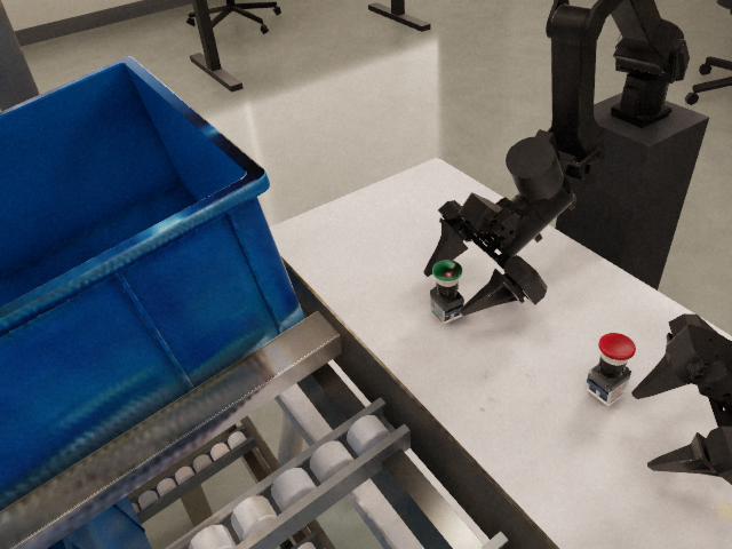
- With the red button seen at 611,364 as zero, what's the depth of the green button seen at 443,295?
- 0.133 meters.
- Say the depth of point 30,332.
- 0.478 meters.
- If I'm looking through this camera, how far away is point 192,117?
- 0.610 meters.
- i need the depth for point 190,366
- 0.584 meters.
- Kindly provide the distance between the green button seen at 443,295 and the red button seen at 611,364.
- 0.227 meters.
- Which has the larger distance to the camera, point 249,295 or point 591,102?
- Point 591,102.
